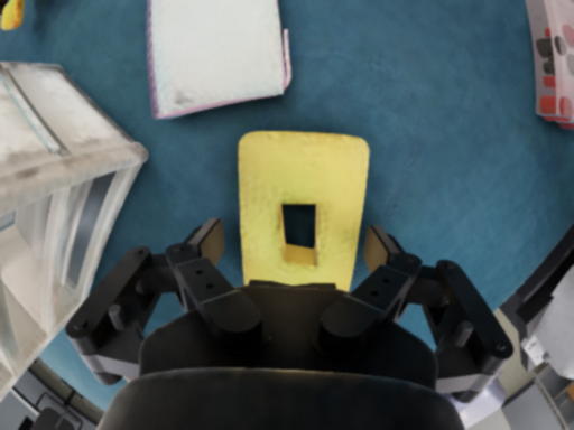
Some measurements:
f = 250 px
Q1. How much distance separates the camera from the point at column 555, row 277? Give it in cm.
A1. 17 cm or so.

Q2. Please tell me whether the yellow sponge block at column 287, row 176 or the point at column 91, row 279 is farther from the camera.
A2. The point at column 91, row 279 is further away.

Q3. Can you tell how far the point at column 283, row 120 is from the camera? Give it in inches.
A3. It's roughly 6 in from the lens.

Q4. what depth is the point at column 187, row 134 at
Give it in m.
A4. Approximately 0.15 m.

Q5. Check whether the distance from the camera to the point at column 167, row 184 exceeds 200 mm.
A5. No.

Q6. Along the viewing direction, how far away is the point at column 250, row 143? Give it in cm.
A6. Around 13 cm.

